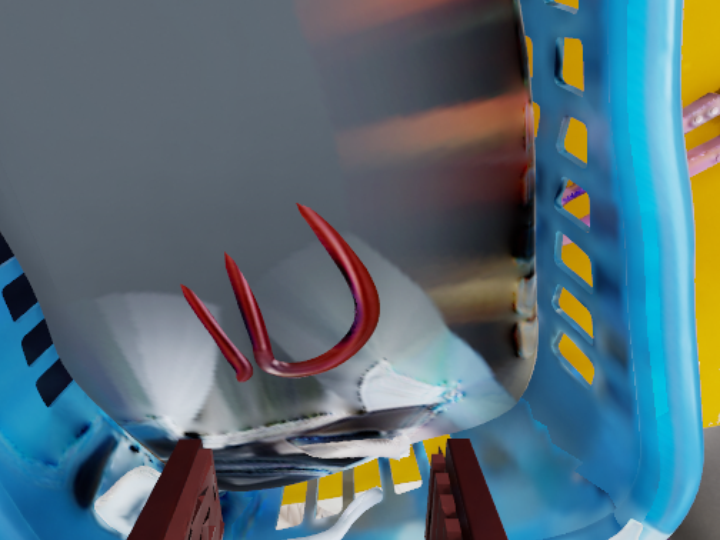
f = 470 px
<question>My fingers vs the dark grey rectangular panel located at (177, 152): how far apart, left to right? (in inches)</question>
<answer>Close to 1.7 inches to the left.</answer>
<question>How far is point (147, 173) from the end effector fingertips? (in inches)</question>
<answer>I'd put it at 3.7 inches.</answer>
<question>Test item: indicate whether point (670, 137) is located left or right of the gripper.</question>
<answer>Hmm, right.</answer>
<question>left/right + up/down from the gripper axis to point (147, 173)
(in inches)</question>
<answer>Move the gripper 2.0 inches to the left and 1.6 inches up.</answer>
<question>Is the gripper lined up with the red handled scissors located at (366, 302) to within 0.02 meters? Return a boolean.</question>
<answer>true</answer>
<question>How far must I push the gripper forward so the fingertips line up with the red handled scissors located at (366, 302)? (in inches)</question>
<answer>2.7 inches forward.</answer>
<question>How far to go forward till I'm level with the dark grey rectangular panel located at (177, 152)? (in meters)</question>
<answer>Still 0.067 meters.</answer>
